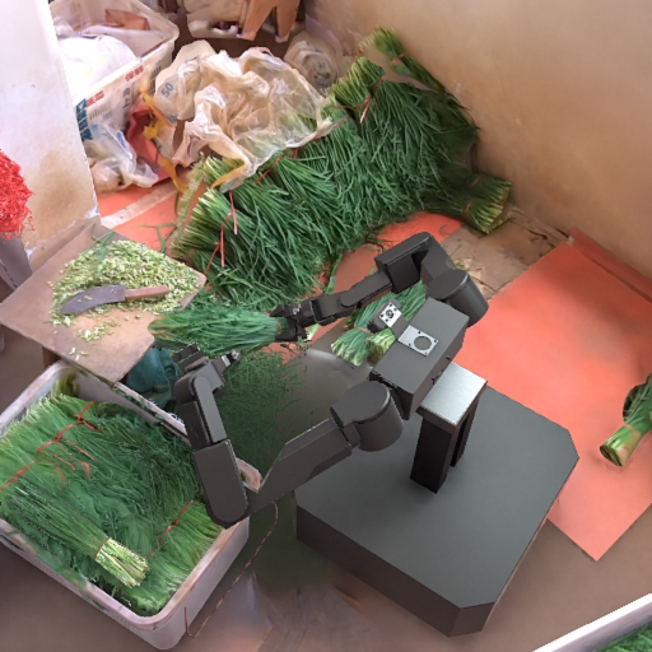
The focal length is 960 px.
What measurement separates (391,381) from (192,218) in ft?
4.106

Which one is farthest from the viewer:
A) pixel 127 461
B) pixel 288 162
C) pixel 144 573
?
pixel 288 162

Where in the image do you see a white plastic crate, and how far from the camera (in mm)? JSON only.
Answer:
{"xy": [224, 554], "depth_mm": 2477}

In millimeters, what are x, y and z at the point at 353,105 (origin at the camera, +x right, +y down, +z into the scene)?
(93, -754, 3288)

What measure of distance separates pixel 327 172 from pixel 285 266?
1.195 ft

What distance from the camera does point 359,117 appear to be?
326.7 cm

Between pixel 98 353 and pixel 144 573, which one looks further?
pixel 98 353

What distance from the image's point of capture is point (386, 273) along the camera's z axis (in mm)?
2628

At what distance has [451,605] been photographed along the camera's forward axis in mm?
2339

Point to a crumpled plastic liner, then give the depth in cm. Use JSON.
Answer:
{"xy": [254, 85], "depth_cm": 318.9}

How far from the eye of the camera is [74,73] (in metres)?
3.394

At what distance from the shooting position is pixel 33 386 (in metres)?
2.519

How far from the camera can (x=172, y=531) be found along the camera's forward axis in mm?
2359

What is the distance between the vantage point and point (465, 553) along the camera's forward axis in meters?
2.407

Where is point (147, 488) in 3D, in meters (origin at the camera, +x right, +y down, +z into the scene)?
(-0.444, 0.403, 2.389)

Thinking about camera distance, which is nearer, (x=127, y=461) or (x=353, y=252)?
(x=127, y=461)

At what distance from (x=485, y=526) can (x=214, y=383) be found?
2.695 feet

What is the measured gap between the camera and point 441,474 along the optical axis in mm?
2413

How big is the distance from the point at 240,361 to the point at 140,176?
0.834 meters
